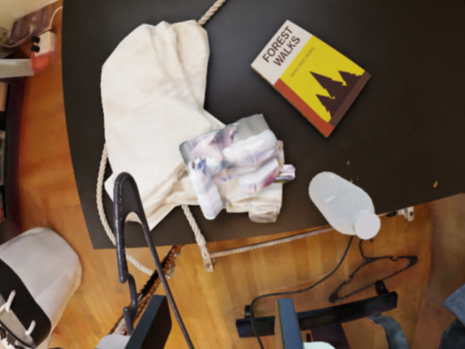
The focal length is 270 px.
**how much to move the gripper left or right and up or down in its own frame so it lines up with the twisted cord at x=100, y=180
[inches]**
Left by 10.5in and down by 1.2in

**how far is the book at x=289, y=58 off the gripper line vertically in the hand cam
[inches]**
Up by 7.0in

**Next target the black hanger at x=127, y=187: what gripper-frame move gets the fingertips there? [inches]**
Left by 4.3in, up by 0.6in and forward by 5.7in

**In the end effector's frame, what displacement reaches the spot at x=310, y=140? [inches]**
Right by 4.6in, up by 1.6in and forward by 13.8in

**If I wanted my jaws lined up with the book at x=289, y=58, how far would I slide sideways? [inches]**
Right by 3.1in

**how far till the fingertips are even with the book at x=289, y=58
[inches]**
13.6in

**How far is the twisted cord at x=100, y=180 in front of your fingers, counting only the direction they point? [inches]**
13.6in

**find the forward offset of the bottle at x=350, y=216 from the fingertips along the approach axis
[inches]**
6.5in

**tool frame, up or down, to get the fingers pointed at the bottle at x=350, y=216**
Down

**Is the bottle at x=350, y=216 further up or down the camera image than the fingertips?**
Up

